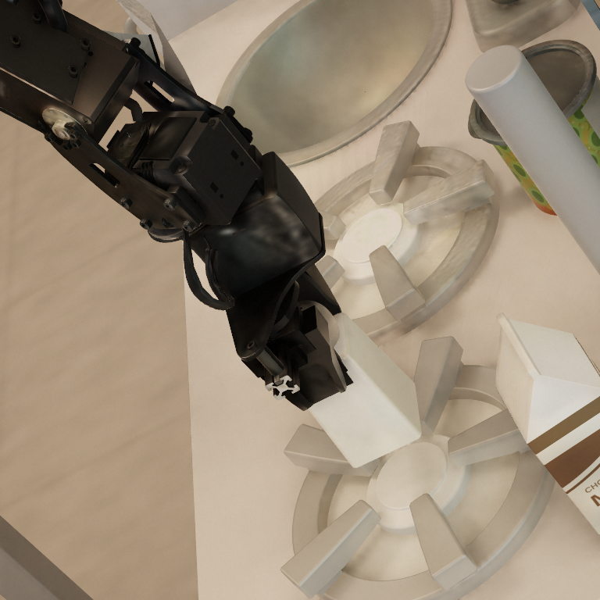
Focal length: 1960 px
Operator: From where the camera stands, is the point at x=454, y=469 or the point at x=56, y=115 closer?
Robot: the point at x=56, y=115
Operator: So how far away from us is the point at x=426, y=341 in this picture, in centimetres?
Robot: approx. 90.0 centimetres
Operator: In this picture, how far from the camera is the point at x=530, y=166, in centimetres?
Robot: approx. 70.7 centimetres
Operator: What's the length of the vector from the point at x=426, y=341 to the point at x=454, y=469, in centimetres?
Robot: approx. 7.2 centimetres
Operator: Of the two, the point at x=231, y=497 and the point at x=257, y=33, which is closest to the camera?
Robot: the point at x=231, y=497
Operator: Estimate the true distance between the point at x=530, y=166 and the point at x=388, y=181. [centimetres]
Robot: approx. 29.9 centimetres
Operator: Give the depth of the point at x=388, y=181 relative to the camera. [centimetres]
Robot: approx. 100.3 centimetres
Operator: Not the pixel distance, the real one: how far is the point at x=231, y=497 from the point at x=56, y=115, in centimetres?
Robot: approx. 28.6 centimetres
